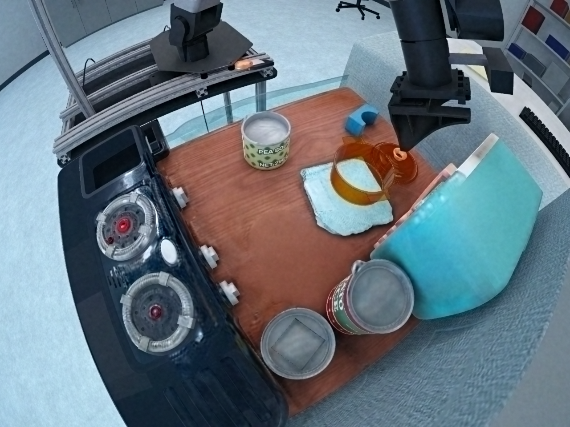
measured depth of the orange pot at (384, 178) ... 13.5 inches.
the tomato sauce can at (335, 313) distance from viewpoint ... 9.2 inches.
the pineapple can at (327, 353) distance to camera ... 8.1 inches.
which nearer the dark blue toy stove at (171, 322) vs the light blue towel at (355, 216) ... The dark blue toy stove.
the teal toy microwave at (447, 229) range from camera ... 6.5 inches.
pixel (436, 175) observed depth ... 14.8 inches.
